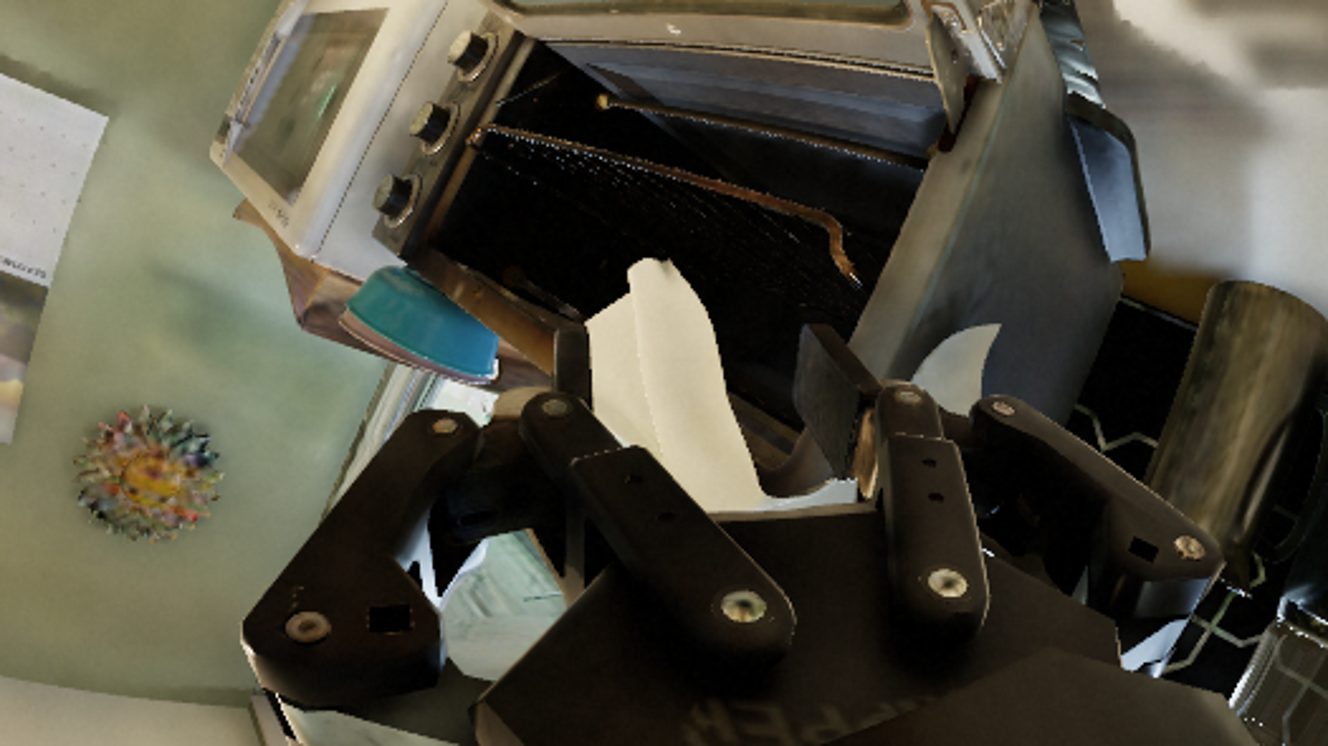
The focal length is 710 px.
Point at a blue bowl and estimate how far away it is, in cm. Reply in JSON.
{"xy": [400, 309], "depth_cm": 44.0}
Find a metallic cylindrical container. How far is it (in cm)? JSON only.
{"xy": [1243, 413], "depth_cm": 29.6}
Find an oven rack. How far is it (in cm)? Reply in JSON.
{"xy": [833, 244], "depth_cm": 23.2}
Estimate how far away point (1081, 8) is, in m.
0.230
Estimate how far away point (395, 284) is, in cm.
44.9
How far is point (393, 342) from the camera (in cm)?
43.5
